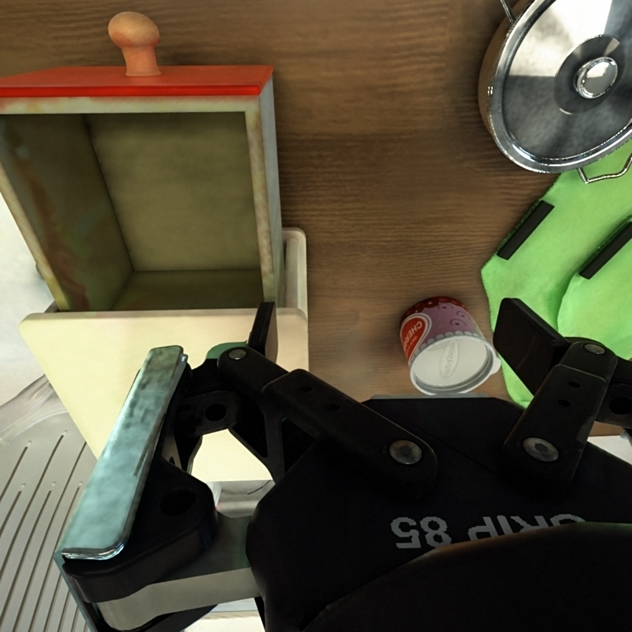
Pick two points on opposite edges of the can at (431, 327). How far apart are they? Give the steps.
True size: about 5.9 cm
Edges: (400, 339), (470, 314)
Apparent size = sqrt((470 - 400)^2 + (339 - 314)^2) = 74 px
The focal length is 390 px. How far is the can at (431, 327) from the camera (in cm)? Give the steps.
Distance from the camera = focal length * true size / apparent size = 390 * 5.9 / 74 = 31.1 cm
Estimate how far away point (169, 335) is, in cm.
20.3
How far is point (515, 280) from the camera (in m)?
0.313
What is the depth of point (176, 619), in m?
0.070
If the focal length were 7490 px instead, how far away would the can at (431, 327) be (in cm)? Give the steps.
Distance from the camera = focal length * true size / apparent size = 7490 * 5.9 / 74 = 597.2 cm
